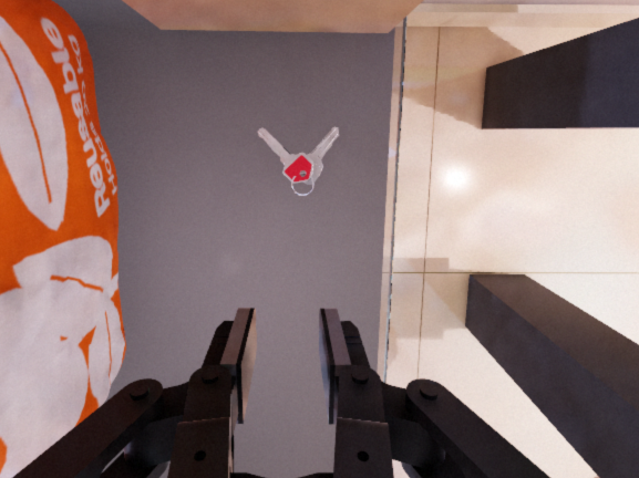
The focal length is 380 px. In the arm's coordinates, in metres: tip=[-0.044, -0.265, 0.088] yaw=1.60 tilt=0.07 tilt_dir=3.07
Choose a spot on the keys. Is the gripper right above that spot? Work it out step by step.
Keys: pixel (310, 169)
Where the gripper would land: (289, 232)
Error right in the image ≈ 0.016 m
Error up in the image ≈ 0.052 m
Image right, in the arm's axes = (cos(yaw), sin(yaw)) = (cos(1.60), sin(1.60)) = (-0.029, 1.000)
Image up, in the arm's axes = (-sin(yaw), cos(yaw)) = (-1.000, -0.029)
Move = error right · image right + error up · image up = 0.016 · (-0.029, 1.000) + 0.052 · (-1.000, -0.029) = (-0.052, 0.014) m
Target = tip + move = (-0.044, -0.265) + (-0.052, 0.014) = (-0.096, -0.251) m
Distance to move = √((-0.052)² + 0.014²) = 0.054 m
Lined up (within 0.02 m)? 0.054 ≥ 0.02, so no
